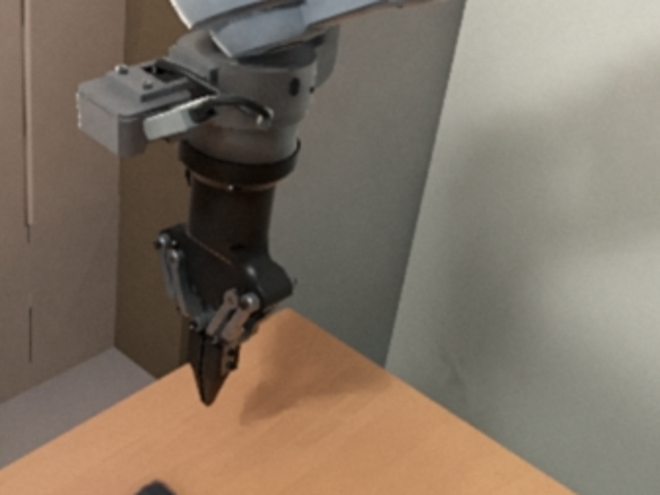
**Is the camera closer to the point at x=38, y=391 than to the point at x=103, y=61? Write 1 for yes and 0 for no.**
0

**Checking: how far is the point at x=55, y=154 from the point at x=517, y=468 (mm)?**
They're about 429 mm apart.

**Please give distance of the point at x=67, y=42 from the point at x=38, y=391. In mm, please.**
Looks like 322 mm.

**Give the depth of the point at x=167, y=24 relative to the camera. In mm, please.**
Around 672 mm.

**The point at x=67, y=42 is how far from the camera (mm)?**
The depth is 670 mm.

**distance camera the point at x=55, y=154
In mm, please.**
712 mm.

**Give the depth of the point at x=405, y=458 relative to the camera. In mm, please.**
I'd say 651 mm.

**In three-dimensional space, how far apart are the point at x=405, y=458 and the point at x=167, y=24 (mm)?**
They're about 368 mm apart.

